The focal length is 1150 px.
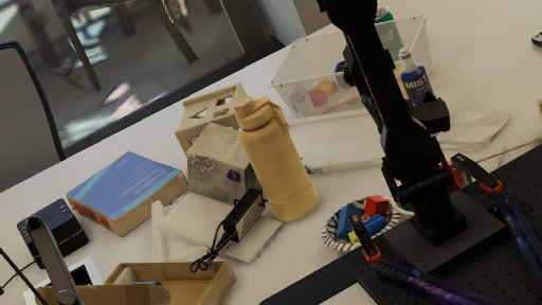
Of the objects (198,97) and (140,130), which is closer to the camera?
(198,97)

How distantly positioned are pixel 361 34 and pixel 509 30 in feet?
3.37

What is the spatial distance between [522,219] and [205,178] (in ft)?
2.72

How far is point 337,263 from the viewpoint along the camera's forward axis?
5.883ft

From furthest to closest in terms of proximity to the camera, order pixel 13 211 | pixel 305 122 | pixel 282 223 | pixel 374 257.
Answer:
pixel 13 211 > pixel 305 122 > pixel 282 223 > pixel 374 257

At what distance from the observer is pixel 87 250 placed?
244.0 cm

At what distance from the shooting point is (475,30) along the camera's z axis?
2597mm

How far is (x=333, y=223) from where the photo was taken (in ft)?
6.91

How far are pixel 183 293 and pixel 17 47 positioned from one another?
3.448 feet

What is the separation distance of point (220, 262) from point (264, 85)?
2.487ft

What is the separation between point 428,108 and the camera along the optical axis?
1.89m

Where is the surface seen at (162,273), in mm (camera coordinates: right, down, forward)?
(-208, 232, 2210)

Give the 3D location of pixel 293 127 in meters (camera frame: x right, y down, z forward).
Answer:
(0.050, -0.054, 2.524)

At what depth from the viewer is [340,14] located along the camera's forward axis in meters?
1.58

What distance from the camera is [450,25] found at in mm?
2664

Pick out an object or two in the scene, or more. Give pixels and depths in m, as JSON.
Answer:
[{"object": "yellow bottle", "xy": [275, 153], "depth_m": 2.149}, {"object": "white napkin", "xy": [482, 124], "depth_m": 2.233}]

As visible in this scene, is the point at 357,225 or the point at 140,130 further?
the point at 140,130

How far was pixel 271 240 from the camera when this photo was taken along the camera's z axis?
2197mm
